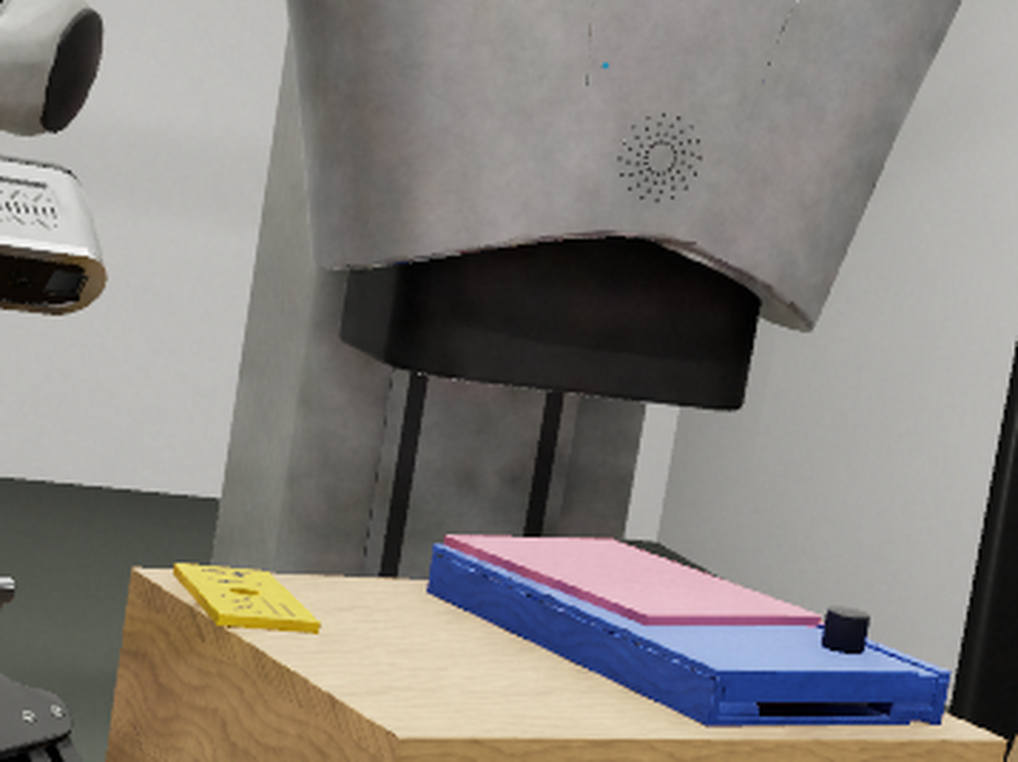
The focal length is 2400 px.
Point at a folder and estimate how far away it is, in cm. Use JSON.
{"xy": [735, 672], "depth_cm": 77.5}
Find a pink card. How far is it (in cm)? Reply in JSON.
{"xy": [618, 567], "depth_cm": 90.7}
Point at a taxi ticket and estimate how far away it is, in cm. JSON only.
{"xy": [209, 587], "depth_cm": 84.7}
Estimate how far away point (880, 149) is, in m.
1.13
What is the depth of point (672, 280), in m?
1.12
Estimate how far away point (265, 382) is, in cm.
129.6
